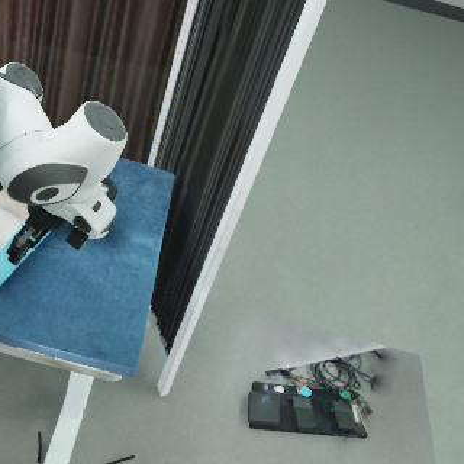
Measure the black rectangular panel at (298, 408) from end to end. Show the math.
Real size ≈ 36.9 cm
Edges: (248, 404), (360, 414)
Apparent size = √((360 − 248)² + (414 − 404)²) = 112 px
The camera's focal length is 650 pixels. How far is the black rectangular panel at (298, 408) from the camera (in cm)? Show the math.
Depth = focal length × real size / apparent size = 650 × 36.9 / 112 = 214.2 cm
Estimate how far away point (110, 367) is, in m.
1.19
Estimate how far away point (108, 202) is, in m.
0.99
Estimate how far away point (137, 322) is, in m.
1.26
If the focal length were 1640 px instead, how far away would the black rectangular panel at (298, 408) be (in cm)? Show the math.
Depth = focal length × real size / apparent size = 1640 × 36.9 / 112 = 540.3 cm
